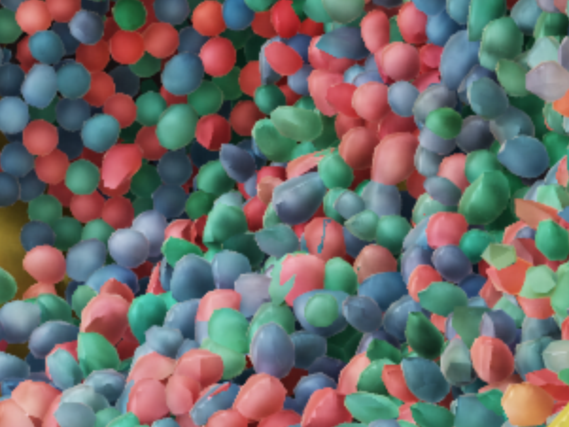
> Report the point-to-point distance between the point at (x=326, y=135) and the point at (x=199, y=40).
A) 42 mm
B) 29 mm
B) 29 mm
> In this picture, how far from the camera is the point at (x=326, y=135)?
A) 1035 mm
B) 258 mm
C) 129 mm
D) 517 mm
B) 258 mm
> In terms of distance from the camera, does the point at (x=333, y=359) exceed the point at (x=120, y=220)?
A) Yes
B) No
B) No
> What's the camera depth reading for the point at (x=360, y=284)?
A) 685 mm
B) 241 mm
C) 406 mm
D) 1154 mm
B) 241 mm
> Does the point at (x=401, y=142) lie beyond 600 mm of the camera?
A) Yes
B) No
B) No
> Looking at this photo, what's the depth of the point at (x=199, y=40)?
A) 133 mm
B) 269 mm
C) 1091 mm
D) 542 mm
B) 269 mm
